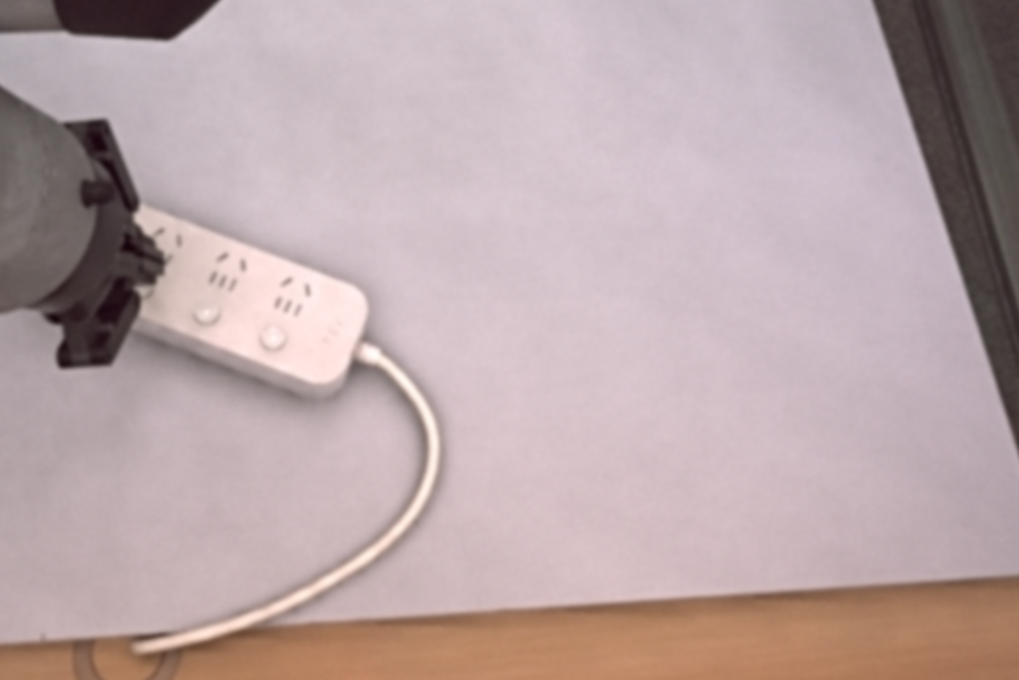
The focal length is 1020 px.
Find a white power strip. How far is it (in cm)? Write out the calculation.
Position in the image: (224, 282)
Edge pixels: (225, 364), (267, 253)
Apparent size = √((267 - 225)² + (364 - 253)²) = 119 px
True size ≈ 7.2 cm
Depth = focal length · true size / apparent size = 1020 · 7.2 / 119 = 61.7 cm
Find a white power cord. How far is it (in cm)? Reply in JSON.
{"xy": [221, 628], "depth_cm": 56.1}
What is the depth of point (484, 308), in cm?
66.6
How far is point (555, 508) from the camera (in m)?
0.618
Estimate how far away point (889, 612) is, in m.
0.635
